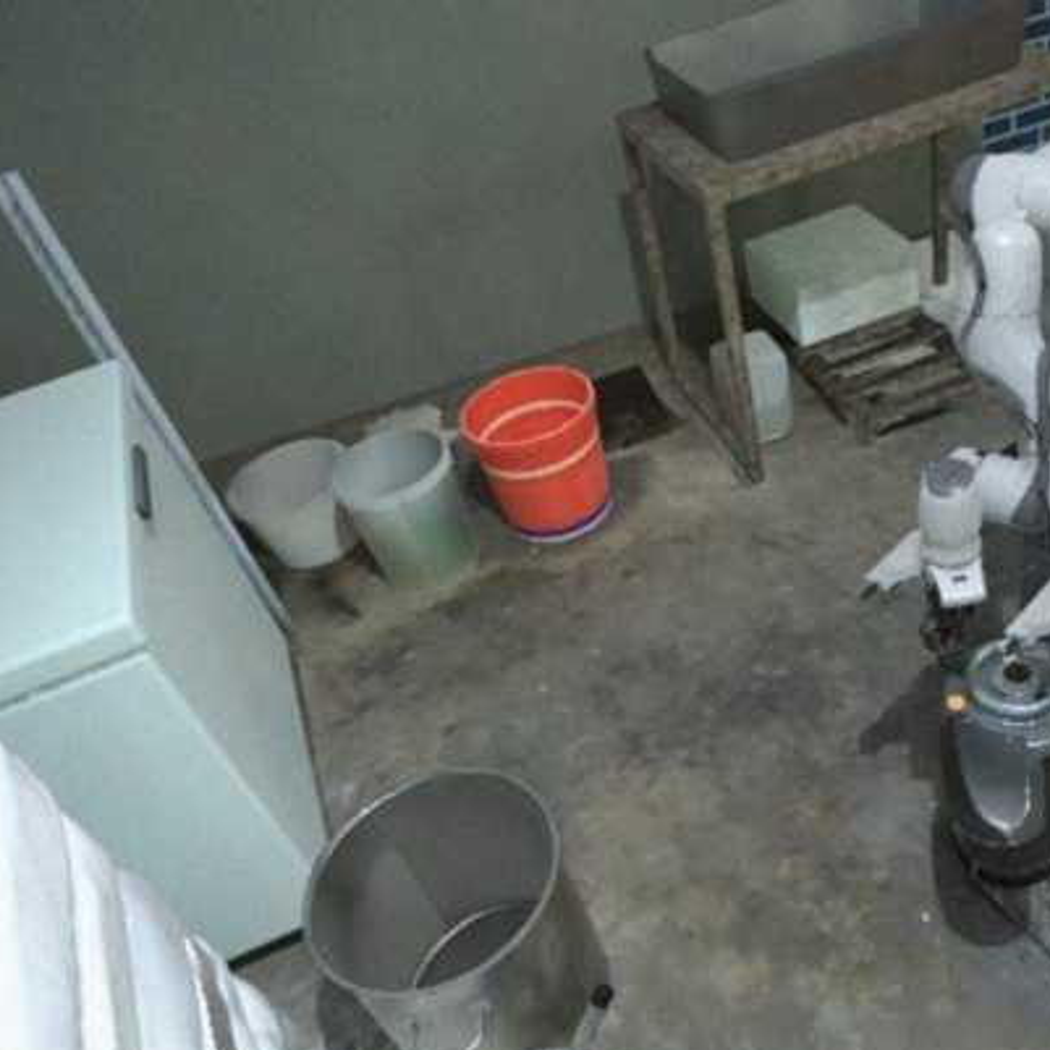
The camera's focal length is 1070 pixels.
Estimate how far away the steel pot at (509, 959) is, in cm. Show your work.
True size ~ 38.8 cm
Opposite edges: (327, 975), (573, 880)
Size in pixels = sqrt((573 - 327)**2 + (975 - 880)**2) = 264 px
Depth = focal length * true size / size in pixels = 1070 * 38.8 / 264 = 157.3 cm
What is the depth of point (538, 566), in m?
2.791
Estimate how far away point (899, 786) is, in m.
2.106
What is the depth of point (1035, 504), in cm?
149.2
